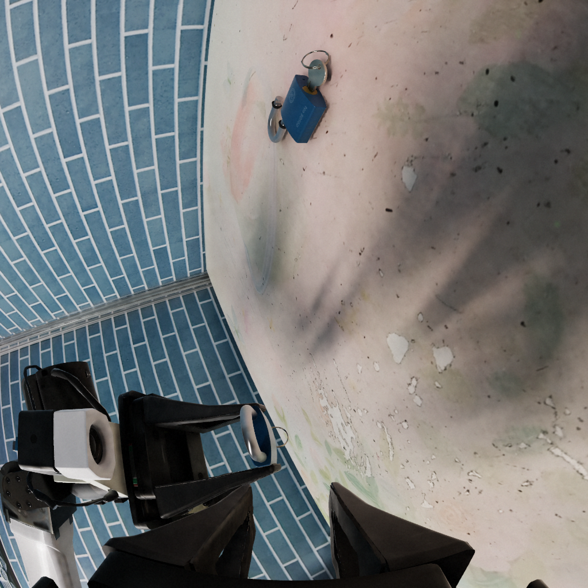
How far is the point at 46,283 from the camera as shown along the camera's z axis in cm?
50.6

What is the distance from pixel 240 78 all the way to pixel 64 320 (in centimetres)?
73.0

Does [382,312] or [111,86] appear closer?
[382,312]

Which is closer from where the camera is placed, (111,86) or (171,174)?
(111,86)

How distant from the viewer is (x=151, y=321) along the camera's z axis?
70.3 centimetres

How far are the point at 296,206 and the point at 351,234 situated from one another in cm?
7.1

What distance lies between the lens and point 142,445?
6.05 inches

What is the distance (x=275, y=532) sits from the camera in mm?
483

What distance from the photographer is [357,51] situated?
0.12 meters

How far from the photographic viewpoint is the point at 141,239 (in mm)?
577

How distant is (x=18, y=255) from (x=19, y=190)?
0.534ft

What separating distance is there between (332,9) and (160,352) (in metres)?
0.72

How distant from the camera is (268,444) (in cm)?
15.2

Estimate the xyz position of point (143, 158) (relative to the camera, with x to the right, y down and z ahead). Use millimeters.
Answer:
(-266, -239, 428)

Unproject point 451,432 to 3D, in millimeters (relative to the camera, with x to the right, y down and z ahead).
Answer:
(93, 82, 142)

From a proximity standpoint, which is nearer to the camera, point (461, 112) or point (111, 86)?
point (461, 112)

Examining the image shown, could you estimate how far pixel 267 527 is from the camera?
48.6 centimetres
